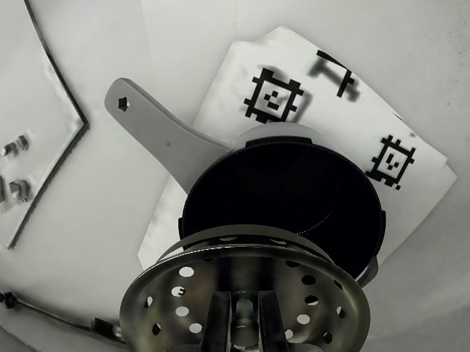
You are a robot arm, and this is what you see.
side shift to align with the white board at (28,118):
246 mm left
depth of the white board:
210 mm
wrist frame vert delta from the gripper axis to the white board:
84 mm up
